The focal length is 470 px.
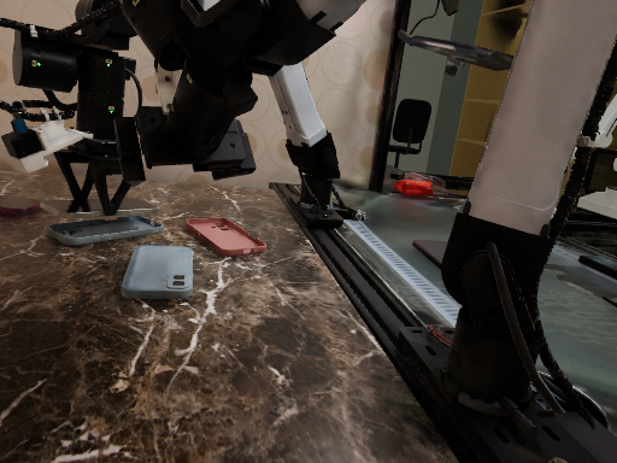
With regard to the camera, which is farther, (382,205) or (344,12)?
(382,205)

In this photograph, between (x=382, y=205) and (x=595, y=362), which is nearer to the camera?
(x=595, y=362)

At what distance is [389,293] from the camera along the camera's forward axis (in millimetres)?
605

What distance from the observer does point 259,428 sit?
33.3 centimetres

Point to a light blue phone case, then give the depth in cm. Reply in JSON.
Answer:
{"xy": [88, 233], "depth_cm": 67.8}

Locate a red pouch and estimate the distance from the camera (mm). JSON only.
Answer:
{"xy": [413, 189], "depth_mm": 1259}

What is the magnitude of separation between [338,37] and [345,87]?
11.9 cm

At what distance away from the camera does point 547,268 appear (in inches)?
30.36

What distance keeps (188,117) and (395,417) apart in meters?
0.304

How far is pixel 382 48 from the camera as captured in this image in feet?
3.961

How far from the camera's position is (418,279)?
651mm

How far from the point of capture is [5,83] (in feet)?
3.460

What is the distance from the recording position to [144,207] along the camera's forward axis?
0.702 meters

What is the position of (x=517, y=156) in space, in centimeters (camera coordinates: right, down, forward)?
(14.0, -5.0, 31.7)

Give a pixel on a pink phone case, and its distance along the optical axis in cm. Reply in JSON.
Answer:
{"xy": [207, 232], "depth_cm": 75.0}

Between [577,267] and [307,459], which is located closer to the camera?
[307,459]

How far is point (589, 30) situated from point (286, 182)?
994 millimetres

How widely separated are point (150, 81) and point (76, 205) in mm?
565

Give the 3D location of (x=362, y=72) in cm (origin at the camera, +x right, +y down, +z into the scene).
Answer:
(13.7, -40.5, 121.4)

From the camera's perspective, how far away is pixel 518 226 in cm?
31.9
